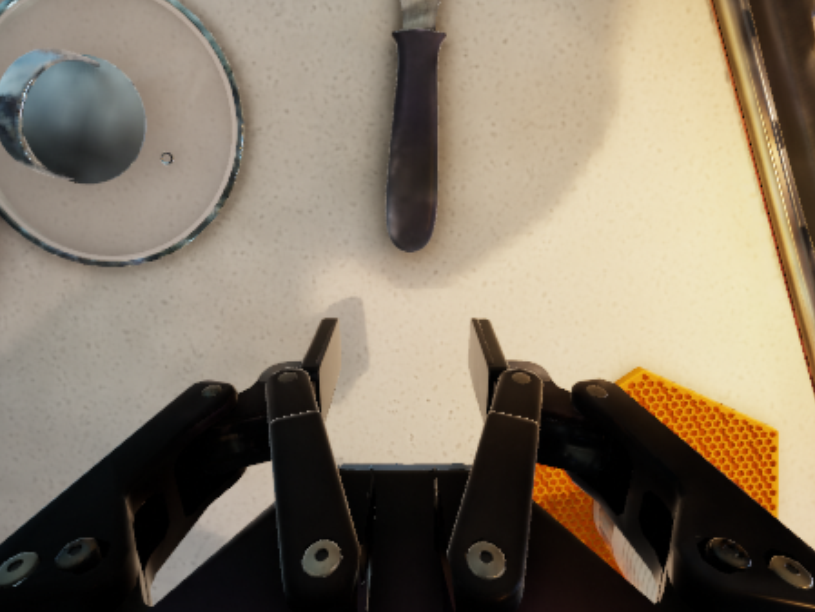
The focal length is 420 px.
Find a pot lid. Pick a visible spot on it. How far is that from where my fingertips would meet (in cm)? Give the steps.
Where the fingertips would meet: at (405, 339), depth ~ 16.6 cm
Pot lid: at (106, 88), depth ~ 23.7 cm
Forward = object depth - fingertip depth = 23.7 - 16.6 = 7.1 cm
Right of the fingertips ~ -16.7 cm
Down from the fingertips ~ -12.6 cm
Straight-line distance = sqrt(forward**2 + right**2 + down**2) = sqrt(7.1**2 + (-16.7)**2 + (-12.6)**2) = 22.1 cm
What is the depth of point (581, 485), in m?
0.11
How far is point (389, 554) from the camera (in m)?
0.07
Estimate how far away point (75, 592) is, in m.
0.07
